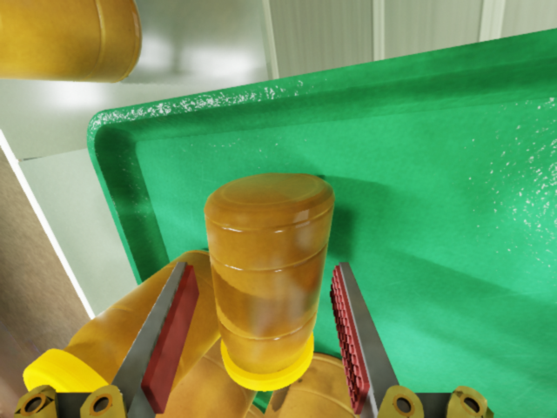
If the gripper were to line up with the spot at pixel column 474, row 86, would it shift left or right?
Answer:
right
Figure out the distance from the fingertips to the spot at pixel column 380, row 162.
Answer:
0.081 m
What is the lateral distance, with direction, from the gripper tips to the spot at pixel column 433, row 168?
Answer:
right: 0.080 m
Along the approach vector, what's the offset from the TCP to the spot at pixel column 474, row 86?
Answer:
0.007 m
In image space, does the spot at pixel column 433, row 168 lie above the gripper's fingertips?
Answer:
yes
